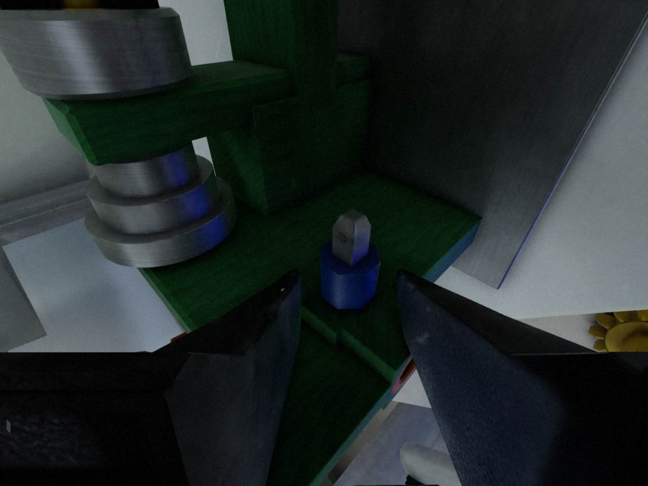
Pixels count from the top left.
1. Depth reading at the shaft at x=353, y=275? Answer in centimetres. Leave out the unit.
9.7
2. Depth reading at the spot at x=522, y=220? Answer in centimetres. Leave out the unit.
14.5
3. Depth reading at the spot at x=602, y=343? Answer in centimetres. Leave out the unit.
20.1
